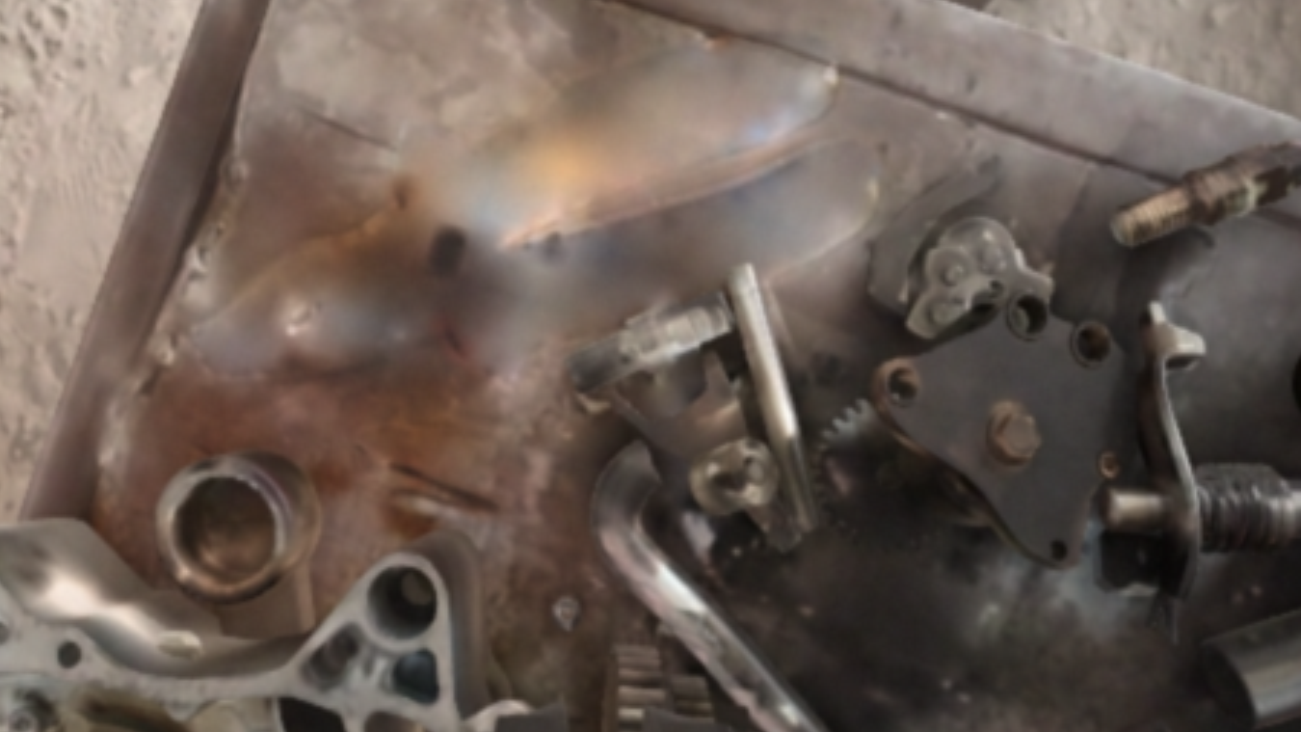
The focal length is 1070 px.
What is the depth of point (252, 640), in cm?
30.8
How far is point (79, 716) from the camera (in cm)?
28.8
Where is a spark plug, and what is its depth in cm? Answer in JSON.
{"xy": [1270, 172], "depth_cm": 27.6}
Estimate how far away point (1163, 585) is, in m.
0.27
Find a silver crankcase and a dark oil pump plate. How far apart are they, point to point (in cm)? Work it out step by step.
Silver crankcase: at (131, 675), depth ≈ 26.5 cm
Dark oil pump plate: at (993, 409), depth ≈ 27.4 cm
Gap in the image plane ≈ 22.8 cm
Depth gap = 27.4 − 26.5 = 0.9 cm
Straight-line distance = √(gap in the image plane² + depth gap²) = √(22.8² + 0.9²) = 22.8 cm
